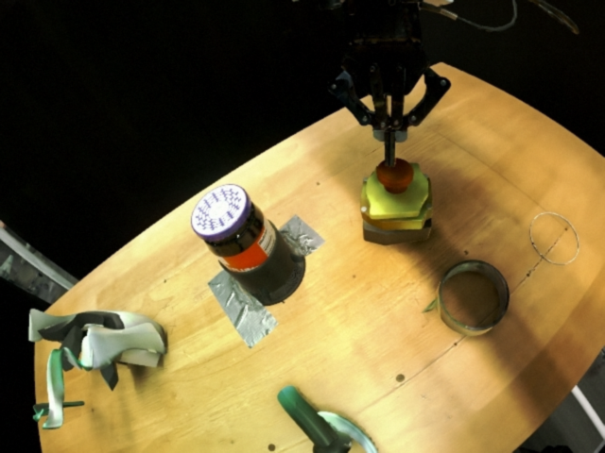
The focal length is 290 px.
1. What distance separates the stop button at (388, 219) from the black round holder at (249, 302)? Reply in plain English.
The straight-line distance between the stop button at (388, 219) and the black round holder at (249, 302) is 0.202 m.
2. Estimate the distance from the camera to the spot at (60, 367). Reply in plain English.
The spot at (60, 367) sits 0.225 m from the camera.
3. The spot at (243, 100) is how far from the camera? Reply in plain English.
The camera depth at the spot at (243, 100) is 0.723 m.
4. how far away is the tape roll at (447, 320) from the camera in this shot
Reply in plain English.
Measured from the camera, the tape roll at (447, 320) is 0.268 m away.
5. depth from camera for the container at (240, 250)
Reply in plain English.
From the lens, the container at (240, 250) is about 0.287 m away.
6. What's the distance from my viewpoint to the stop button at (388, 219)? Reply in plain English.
The stop button at (388, 219) sits 0.321 m from the camera.
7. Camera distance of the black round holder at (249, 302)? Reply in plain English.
The image puts the black round holder at (249, 302) at a depth of 0.363 m.
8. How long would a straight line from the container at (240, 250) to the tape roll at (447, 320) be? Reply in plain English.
In the real scene, the container at (240, 250) and the tape roll at (447, 320) are separated by 0.227 m, point to point.
